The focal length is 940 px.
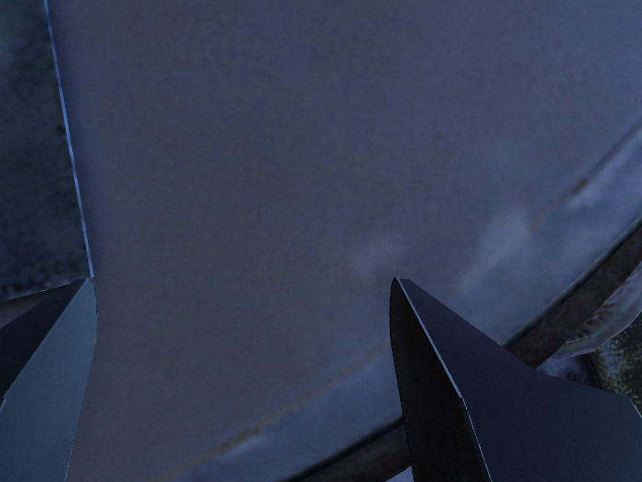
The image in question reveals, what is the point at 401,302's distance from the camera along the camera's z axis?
94 mm

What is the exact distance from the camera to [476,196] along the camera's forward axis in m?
0.153

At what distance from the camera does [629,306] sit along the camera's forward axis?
25.4cm

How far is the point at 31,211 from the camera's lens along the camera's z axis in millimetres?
147

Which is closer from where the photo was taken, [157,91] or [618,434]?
[618,434]

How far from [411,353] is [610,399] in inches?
0.93

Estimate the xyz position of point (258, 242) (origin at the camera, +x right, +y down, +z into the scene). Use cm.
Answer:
(-1.0, 0.0, 15.1)

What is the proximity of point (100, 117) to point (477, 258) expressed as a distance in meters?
0.065

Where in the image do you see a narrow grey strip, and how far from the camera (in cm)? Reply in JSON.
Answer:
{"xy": [31, 247], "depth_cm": 14.7}

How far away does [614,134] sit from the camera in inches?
6.07

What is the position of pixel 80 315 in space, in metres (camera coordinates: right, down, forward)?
(-0.024, 0.007, 0.091)

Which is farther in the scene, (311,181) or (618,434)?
(311,181)

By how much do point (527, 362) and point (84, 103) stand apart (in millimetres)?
90

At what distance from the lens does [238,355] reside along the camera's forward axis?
0.494ft

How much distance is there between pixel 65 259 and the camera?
0.147 m

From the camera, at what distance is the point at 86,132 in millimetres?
151

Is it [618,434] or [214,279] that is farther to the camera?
[214,279]
